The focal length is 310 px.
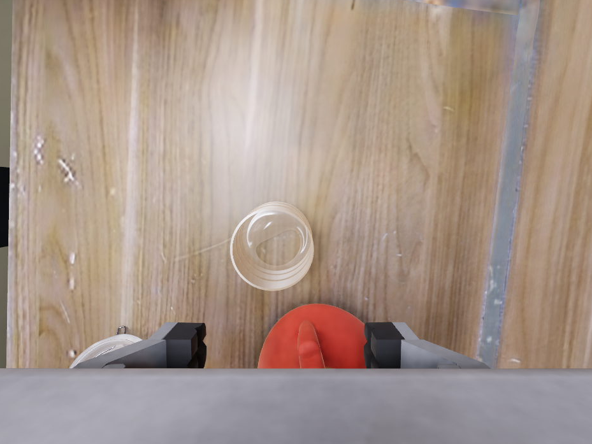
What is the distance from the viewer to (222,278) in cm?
29.7

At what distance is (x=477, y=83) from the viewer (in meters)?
0.28

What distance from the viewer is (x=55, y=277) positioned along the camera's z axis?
29.4 cm

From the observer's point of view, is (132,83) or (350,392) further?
(132,83)

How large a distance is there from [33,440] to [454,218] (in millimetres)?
314

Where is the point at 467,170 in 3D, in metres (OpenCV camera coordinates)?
(0.160, -0.048, 0.292)

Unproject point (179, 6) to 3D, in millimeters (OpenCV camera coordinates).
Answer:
(-104, -192, 274)

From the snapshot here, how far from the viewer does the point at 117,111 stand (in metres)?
0.28

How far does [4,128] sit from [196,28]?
1297 millimetres

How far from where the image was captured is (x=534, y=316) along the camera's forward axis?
1.004 ft

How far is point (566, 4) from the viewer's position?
279 mm

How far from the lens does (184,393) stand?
6.1 centimetres

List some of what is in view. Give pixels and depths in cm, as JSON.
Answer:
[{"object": "clear cup", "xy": [266, 277], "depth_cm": 26.0}]

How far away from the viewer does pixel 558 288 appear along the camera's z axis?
0.997ft

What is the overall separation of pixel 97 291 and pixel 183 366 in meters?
0.25

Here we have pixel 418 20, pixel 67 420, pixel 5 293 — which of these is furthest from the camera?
pixel 5 293

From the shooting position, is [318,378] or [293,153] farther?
[293,153]

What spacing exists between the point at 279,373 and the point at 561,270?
0.35 metres
